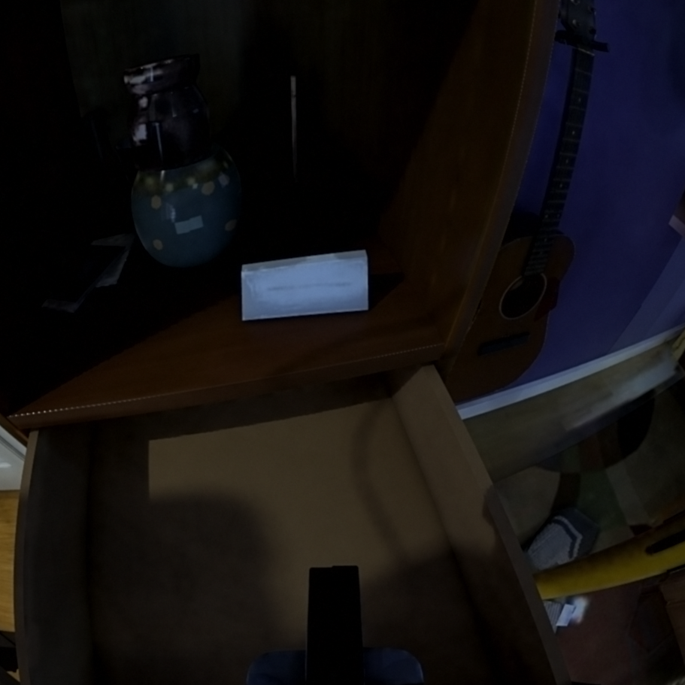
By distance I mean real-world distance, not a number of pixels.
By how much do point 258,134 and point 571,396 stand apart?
5.755ft

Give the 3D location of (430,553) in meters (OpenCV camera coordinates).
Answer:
(0.073, 0.171, 0.257)

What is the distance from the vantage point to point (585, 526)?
1102mm

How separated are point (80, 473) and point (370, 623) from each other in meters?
0.282

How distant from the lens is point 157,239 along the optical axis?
0.252m

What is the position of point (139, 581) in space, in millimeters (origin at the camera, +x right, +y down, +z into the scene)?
(-163, 197, 219)

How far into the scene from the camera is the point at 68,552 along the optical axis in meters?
0.199

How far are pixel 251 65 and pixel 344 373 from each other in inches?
16.24

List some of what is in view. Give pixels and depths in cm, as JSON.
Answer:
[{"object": "jar", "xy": [154, 109], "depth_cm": 18.9}, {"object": "yellow post", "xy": [664, 544], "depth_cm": 27.2}]

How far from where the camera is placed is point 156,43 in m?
0.299

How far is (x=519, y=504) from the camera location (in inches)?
47.28

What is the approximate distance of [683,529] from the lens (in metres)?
0.253

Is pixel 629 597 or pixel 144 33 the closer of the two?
pixel 144 33

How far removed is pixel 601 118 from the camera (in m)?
0.555

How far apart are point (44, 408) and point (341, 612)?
24.9 cm

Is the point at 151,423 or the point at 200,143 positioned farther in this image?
the point at 151,423

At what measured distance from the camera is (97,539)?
236 millimetres

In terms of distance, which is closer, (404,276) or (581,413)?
(404,276)
